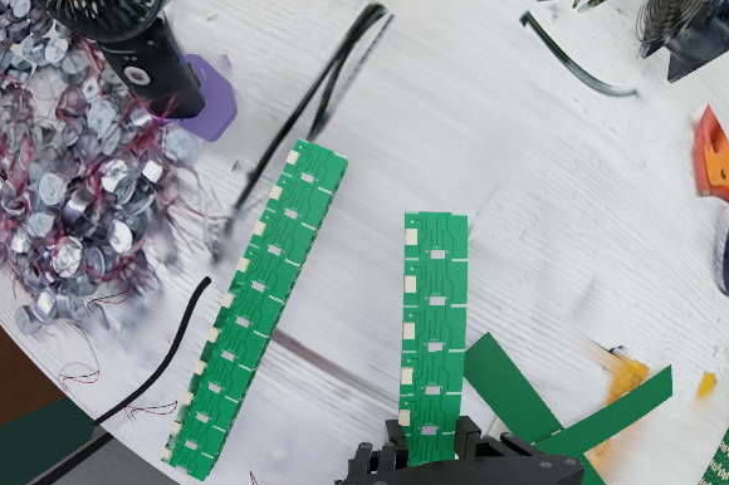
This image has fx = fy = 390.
The planar move that aligns the end effector with the orange angular block at (x=720, y=172) is 30 cm right and 15 cm up.
